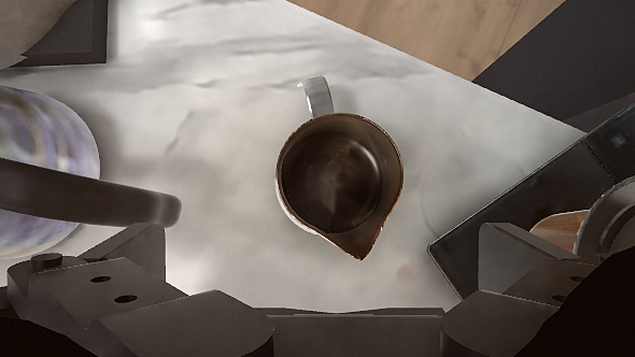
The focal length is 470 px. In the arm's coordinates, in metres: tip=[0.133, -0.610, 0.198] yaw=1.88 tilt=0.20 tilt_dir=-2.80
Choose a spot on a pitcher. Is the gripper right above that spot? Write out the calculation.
Pitcher: pixel (332, 173)
Going straight down, the gripper lands at: (314, 234)
Gap right in the image ≈ 0.012 m
Gap up in the image ≈ 0.042 m
Image right, in the arm's axes = (cos(yaw), sin(yaw)) = (cos(1.88), sin(1.88)) = (-0.304, 0.953)
Image up, in the arm's axes = (-sin(yaw), cos(yaw)) = (-0.953, -0.304)
Move = gap right × image right + gap up × image up = 0.012 × (-0.304, 0.953) + 0.042 × (-0.953, -0.304) = (-0.044, -0.001) m
Goal = tip + move = (0.133, -0.610) + (-0.044, -0.001) = (0.089, -0.611) m
Length of the move = √((-0.044)² + (-0.001)²) = 0.044 m
Lined up (within 0.02 m)? 0.044 ≥ 0.02, so no
